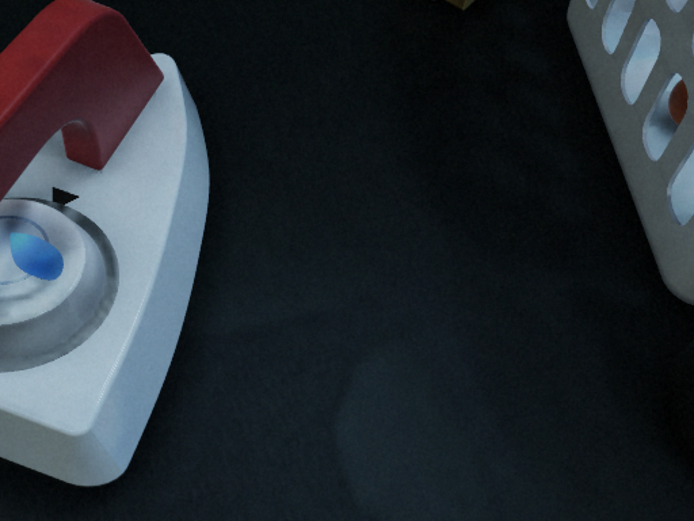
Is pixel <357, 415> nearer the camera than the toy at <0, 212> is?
No.
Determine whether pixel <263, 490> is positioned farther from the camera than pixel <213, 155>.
No.
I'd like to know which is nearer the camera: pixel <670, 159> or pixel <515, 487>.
pixel <515, 487>
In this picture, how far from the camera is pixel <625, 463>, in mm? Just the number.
199
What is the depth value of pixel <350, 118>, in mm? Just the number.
255
